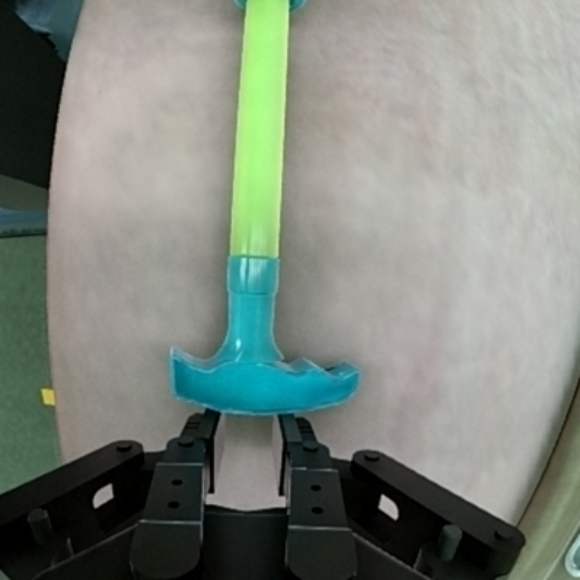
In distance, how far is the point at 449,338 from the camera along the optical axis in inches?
6.46

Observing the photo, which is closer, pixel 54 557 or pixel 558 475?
pixel 54 557

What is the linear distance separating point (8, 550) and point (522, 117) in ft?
0.86

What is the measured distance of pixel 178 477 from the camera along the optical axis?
3.03 inches

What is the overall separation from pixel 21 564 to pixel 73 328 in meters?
0.11

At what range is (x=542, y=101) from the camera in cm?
16.3

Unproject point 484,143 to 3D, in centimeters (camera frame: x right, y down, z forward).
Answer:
(9.5, -7.4, 16.1)

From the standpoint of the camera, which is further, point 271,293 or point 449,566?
point 271,293

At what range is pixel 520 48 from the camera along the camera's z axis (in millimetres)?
160

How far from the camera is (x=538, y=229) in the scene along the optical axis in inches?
6.54

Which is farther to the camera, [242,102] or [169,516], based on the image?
[242,102]

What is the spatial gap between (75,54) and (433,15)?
17.8cm

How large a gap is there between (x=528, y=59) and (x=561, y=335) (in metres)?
0.16

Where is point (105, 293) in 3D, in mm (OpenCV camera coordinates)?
(-78, 0, 148)

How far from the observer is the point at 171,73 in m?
0.14

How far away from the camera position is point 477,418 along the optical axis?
169 mm

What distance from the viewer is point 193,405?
154mm
